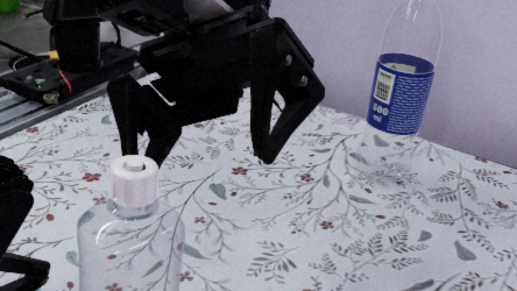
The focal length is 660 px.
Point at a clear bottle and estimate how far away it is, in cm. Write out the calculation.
Location: (394, 106)
Edge pixels: (375, 70), (431, 84)
Size in pixels = √((431 - 375)² + (84 - 70)²) = 58 px
Actual size ≈ 6.0 cm
Distance from the camera = focal length × actual size / size in pixels = 660 × 6.0 / 58 = 68.3 cm
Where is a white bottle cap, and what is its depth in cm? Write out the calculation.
Location: (140, 182)
Edge pixels: (109, 181), (158, 181)
Size in pixels = 158 - 109 = 49 px
Actual size ≈ 2.7 cm
Distance from the camera = focal length × actual size / size in pixels = 660 × 2.7 / 49 = 36.4 cm
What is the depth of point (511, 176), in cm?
79.3
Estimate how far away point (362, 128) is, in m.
0.874
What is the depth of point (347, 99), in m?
0.955
